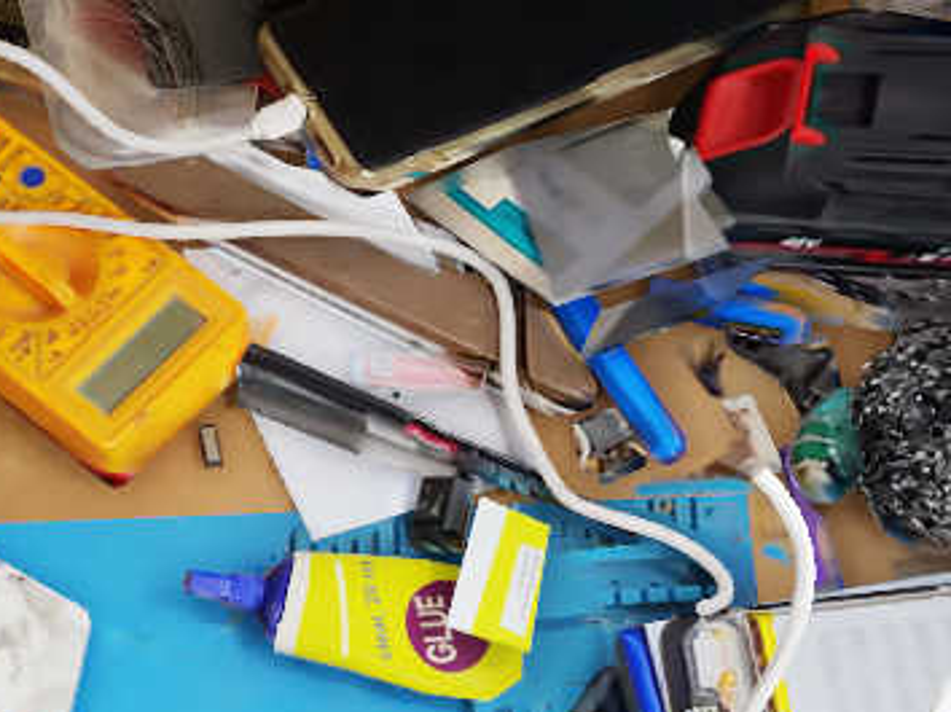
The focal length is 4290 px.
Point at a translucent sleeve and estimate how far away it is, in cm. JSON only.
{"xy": [627, 202], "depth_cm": 135.3}
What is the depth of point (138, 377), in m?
1.346
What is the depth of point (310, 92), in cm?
136.9
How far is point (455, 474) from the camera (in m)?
1.339
